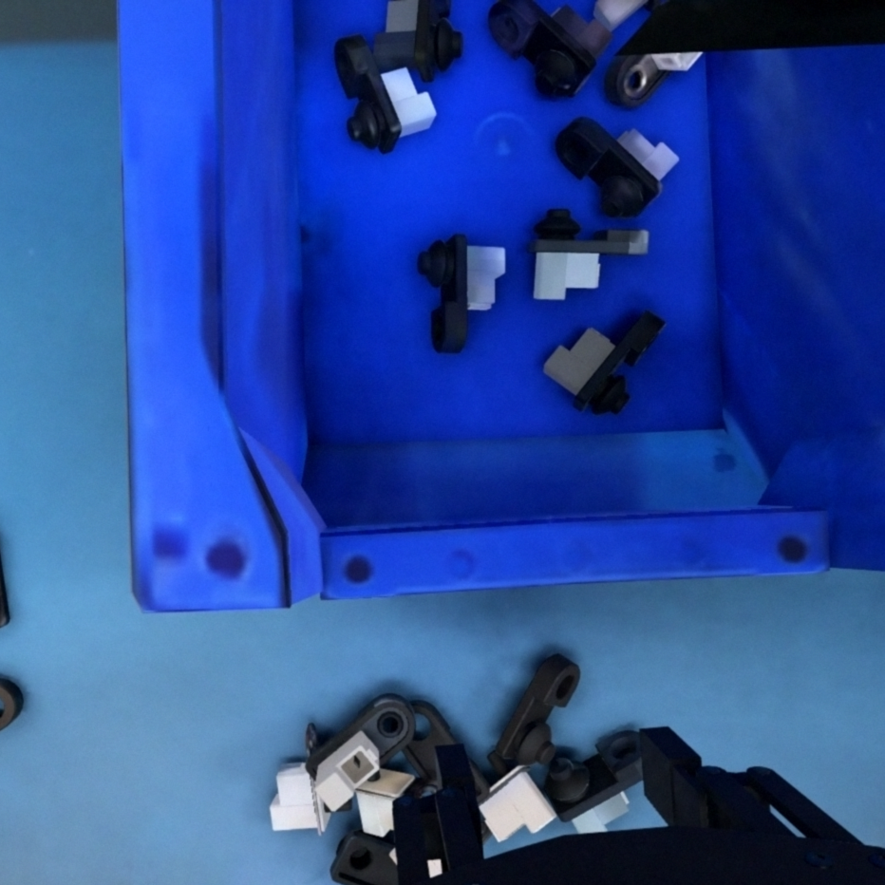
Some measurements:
what sideways move puts the gripper in line with the black white component at <590, 377>? In millimetres, please.
right by 37 millimetres

I want to know the distance between the gripper fingertips and the point at <408, 711>. In millimetres, please.
~101 millimetres

Give the along-axis distance from the fingertip plane to the black white component at <590, 377>. In millimetres, please.
~96 millimetres

what correction lines the end effector up with the point at <638, 409>? horizontal and vertical
In millimetres, please.
right by 62 millimetres, up by 101 millimetres

